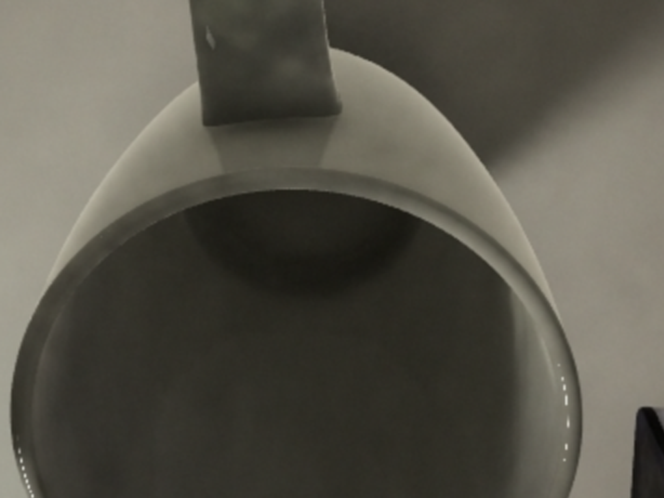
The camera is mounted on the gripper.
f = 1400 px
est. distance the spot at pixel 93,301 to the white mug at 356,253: 7.0 centimeters.
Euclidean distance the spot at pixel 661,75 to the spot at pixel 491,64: 3.2 centimeters.
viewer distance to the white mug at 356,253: 26.8 centimeters.
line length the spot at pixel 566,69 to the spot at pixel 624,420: 7.7 centimeters.
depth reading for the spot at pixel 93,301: 21.0 centimeters.
